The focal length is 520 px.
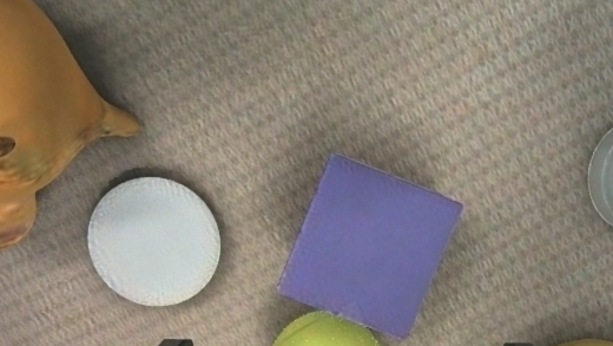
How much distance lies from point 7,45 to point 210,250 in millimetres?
139

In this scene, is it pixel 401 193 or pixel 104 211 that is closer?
pixel 401 193

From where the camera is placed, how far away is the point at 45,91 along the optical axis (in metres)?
0.256

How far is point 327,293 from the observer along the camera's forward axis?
0.250 m

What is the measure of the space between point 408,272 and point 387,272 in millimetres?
10

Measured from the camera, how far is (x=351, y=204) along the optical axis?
0.800 feet

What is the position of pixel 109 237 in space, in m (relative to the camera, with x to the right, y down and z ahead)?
(-0.113, 0.039, 0.317)

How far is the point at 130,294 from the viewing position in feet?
1.043

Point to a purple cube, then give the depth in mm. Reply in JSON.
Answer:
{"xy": [366, 229], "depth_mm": 244}

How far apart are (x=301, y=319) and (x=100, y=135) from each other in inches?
6.04

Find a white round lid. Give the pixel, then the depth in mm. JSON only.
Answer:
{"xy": [153, 258], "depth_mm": 315}

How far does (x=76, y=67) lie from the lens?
0.286 m

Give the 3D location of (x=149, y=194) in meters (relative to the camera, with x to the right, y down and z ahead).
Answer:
(-0.089, 0.014, 0.313)

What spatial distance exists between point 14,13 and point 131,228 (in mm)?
121

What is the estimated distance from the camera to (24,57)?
25.0 cm

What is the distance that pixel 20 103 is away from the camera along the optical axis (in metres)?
0.245

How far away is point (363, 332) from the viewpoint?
28.3cm
